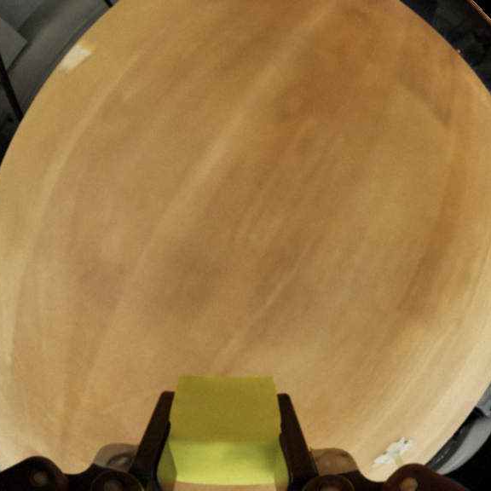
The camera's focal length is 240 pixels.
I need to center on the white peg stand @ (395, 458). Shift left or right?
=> right
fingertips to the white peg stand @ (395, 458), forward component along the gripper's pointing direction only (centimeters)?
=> 4.6
